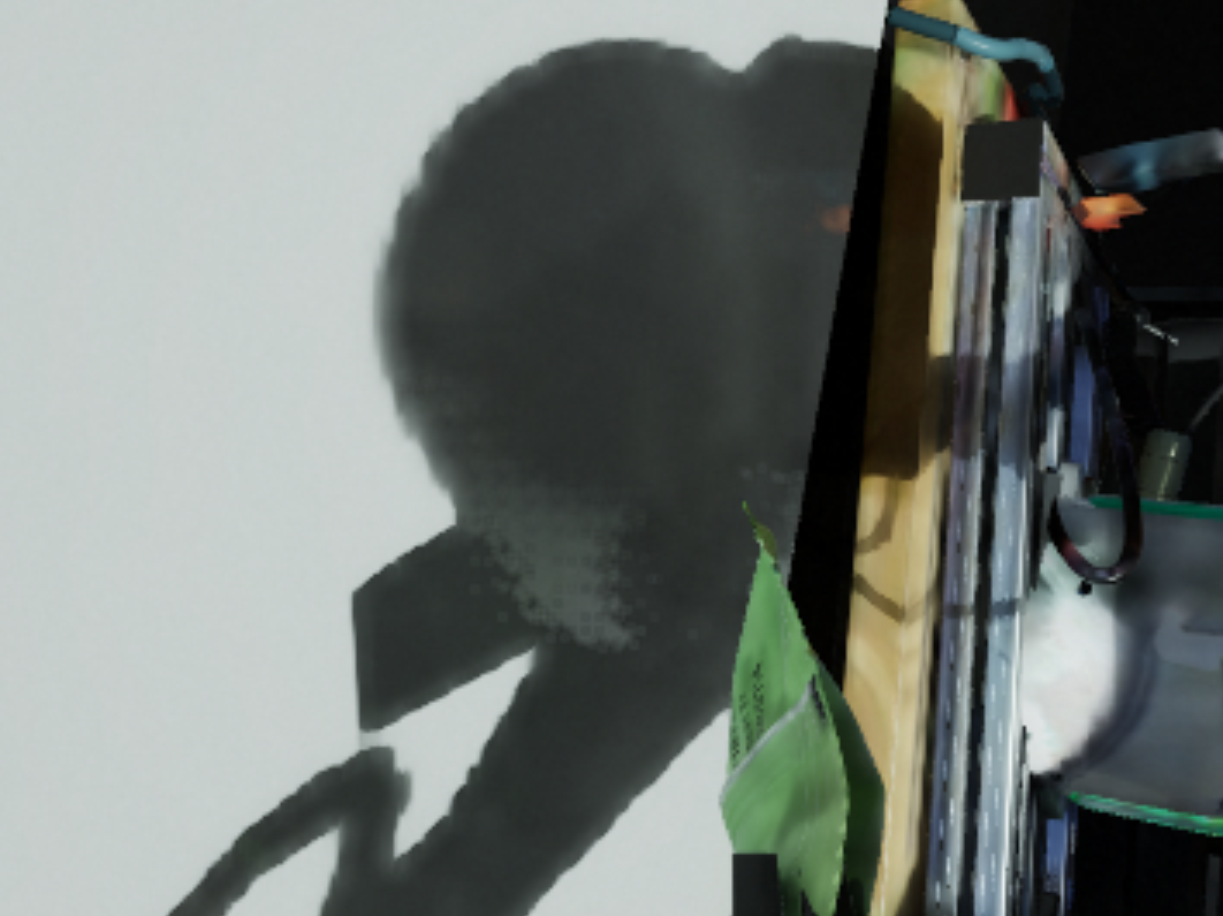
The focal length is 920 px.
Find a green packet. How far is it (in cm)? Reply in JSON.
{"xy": [789, 699], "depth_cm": 15.6}
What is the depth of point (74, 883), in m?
0.120
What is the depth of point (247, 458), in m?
0.137
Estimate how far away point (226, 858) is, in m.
0.139
